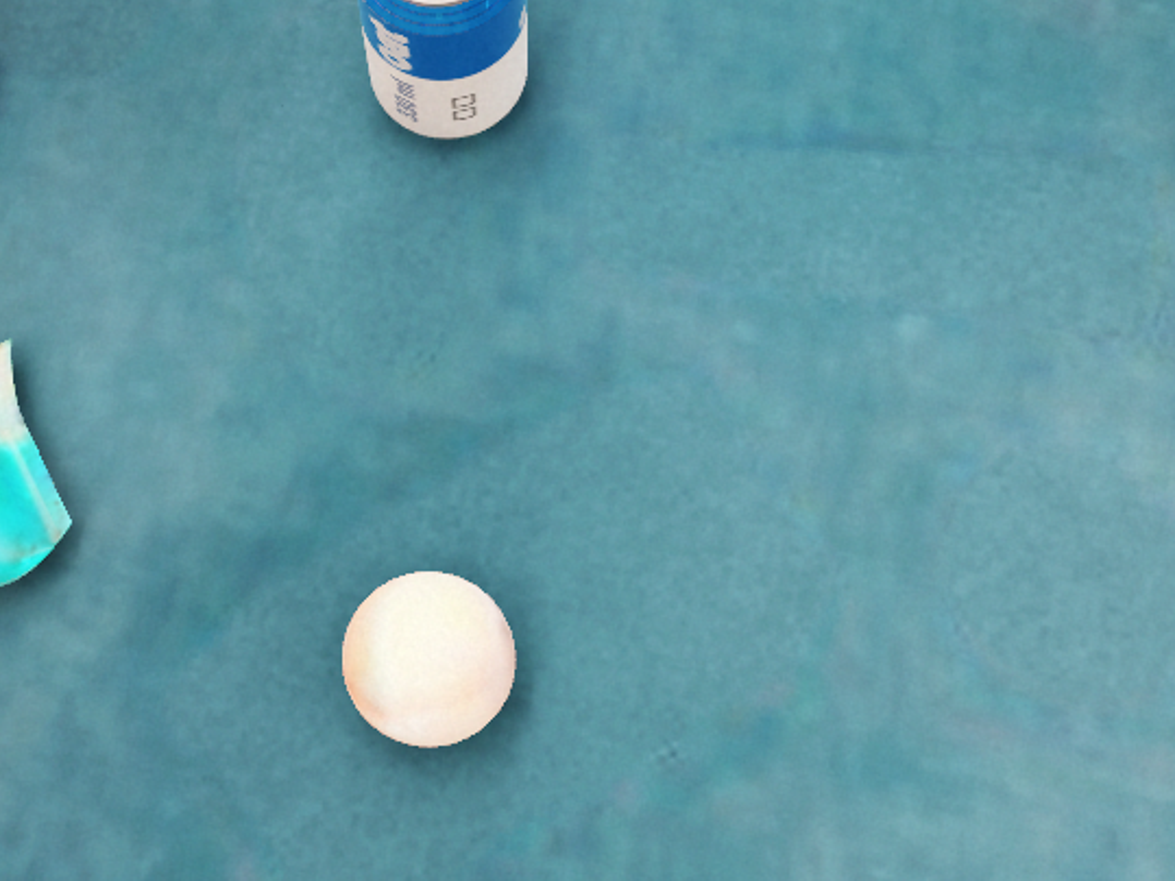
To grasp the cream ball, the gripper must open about six centimetres.
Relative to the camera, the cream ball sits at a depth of seventy-eight centimetres.
